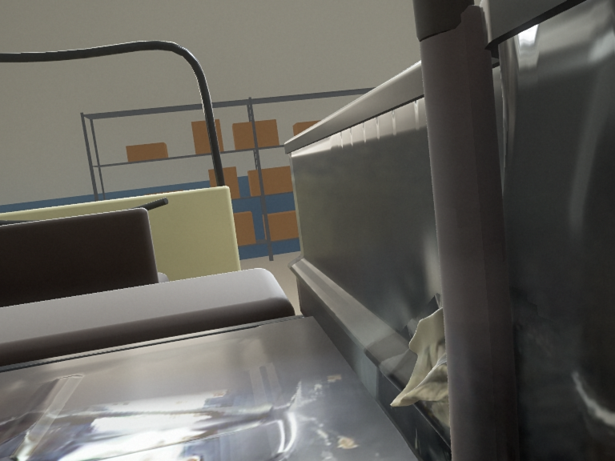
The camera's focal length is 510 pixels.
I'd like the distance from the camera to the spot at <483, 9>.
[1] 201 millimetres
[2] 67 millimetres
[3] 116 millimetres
1
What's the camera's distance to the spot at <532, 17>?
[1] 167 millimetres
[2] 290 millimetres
1
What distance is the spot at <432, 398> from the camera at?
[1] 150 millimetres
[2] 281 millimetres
2
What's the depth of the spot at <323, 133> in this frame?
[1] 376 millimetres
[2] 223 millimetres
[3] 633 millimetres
3
